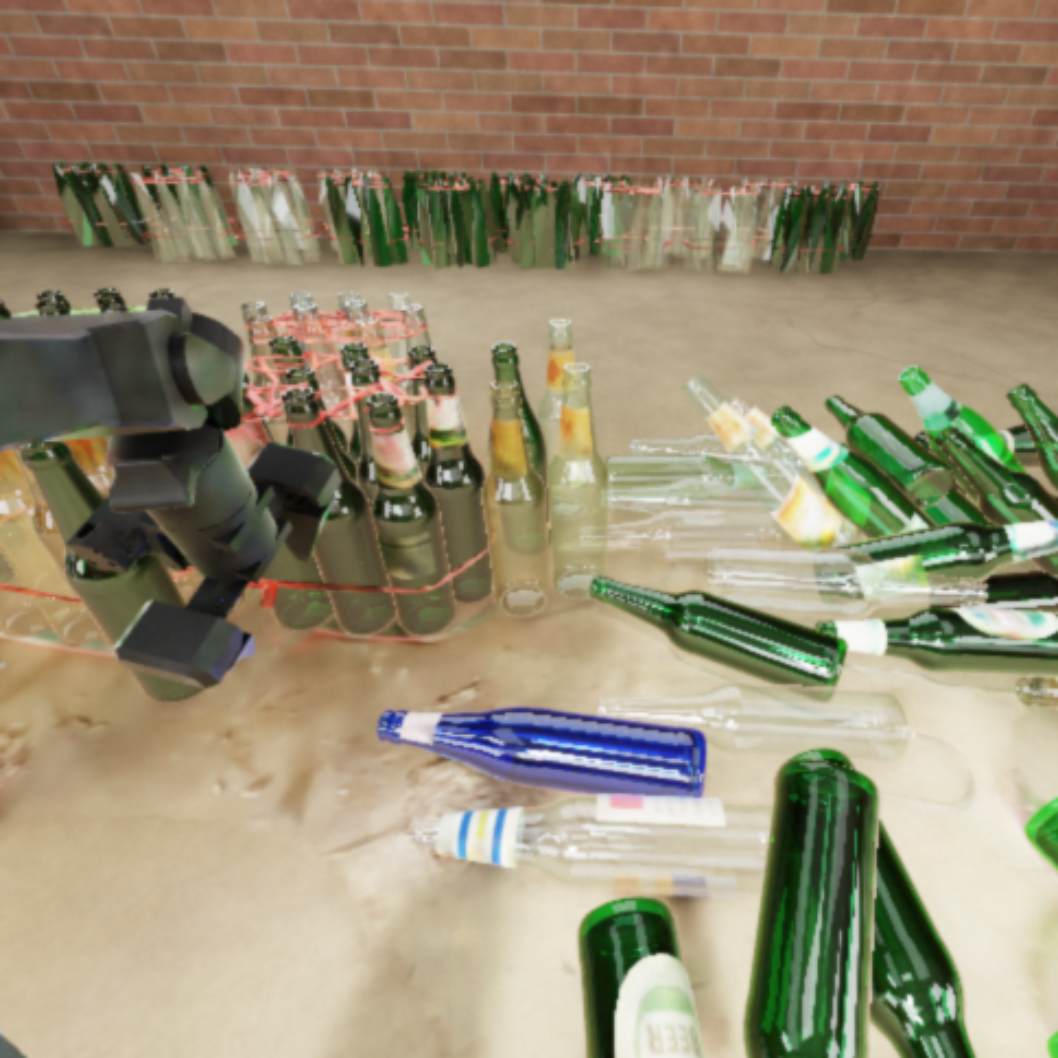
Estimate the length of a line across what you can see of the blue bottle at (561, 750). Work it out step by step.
Actual span ≈ 27.4 cm
Edges: (376, 726), (705, 770)
Span in the image = √((705 − 376)² + (770 − 726)²) = 332 px
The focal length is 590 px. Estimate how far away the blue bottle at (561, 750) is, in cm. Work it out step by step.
Depth = focal length × actual span / span in the image = 590 × 27.4 / 332 = 48.7 cm
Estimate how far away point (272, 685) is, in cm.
58.2
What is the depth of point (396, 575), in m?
0.587
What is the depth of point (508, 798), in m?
0.492
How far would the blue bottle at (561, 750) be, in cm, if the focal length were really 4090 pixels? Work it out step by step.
Depth = focal length × actual span / span in the image = 4090 × 27.4 / 332 = 337.5 cm
